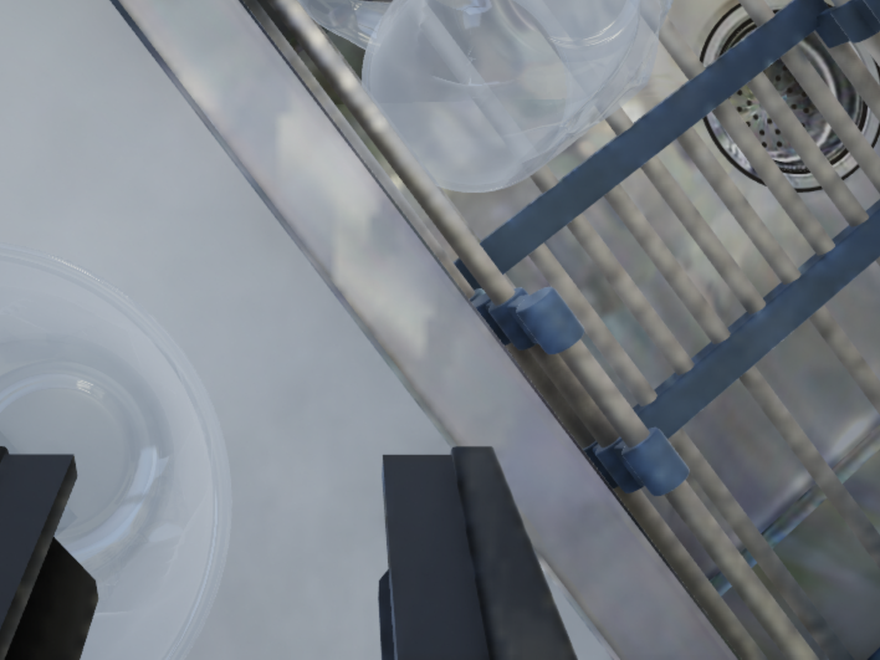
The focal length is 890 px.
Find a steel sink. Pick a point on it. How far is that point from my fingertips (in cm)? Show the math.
Where the fingertips would meet: pixel (233, 530), depth ~ 10.2 cm
Steel sink: pixel (265, 83), depth ~ 22.0 cm
Forward = object depth - fingertip depth = 22.0 - 10.2 = 11.8 cm
Right of the fingertips ~ -0.6 cm
Down from the fingertips ~ -8.0 cm
Total distance = sqrt(forward**2 + right**2 + down**2) = sqrt(11.8**2 + (-0.6)**2 + (-8.0)**2) = 14.3 cm
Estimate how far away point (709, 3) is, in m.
0.473
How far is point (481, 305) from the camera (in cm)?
26.9
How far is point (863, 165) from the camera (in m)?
0.333
